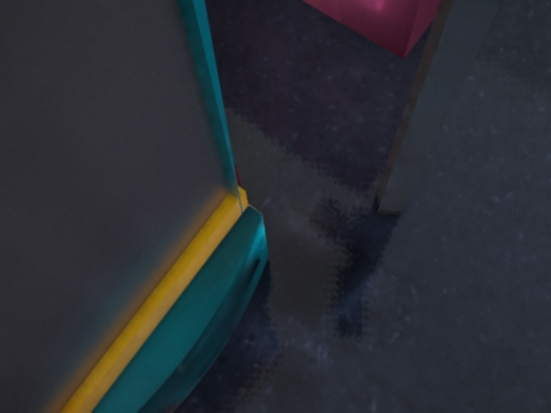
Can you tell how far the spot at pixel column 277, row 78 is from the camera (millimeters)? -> 1351 millimeters.
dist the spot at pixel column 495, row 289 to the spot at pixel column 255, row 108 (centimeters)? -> 53.5 centimeters.
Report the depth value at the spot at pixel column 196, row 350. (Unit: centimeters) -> 98.5 centimeters.
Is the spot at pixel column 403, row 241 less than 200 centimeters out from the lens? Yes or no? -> Yes.
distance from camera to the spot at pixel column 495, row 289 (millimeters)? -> 1214 millimeters.
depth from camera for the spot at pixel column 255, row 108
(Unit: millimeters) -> 1332 millimeters.
